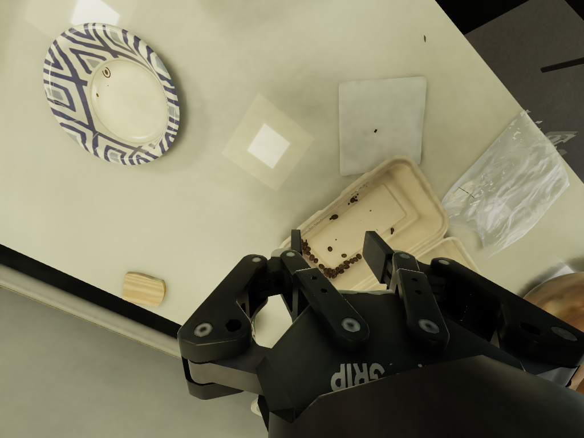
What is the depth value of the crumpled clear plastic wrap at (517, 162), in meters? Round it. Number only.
0.33

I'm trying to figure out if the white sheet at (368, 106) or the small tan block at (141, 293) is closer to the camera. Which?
white sheet

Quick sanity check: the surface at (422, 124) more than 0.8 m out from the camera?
no

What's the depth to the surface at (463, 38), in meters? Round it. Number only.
0.29

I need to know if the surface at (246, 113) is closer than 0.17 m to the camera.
no

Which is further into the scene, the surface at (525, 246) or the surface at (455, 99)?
surface at (525, 246)

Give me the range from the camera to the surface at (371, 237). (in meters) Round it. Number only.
0.16

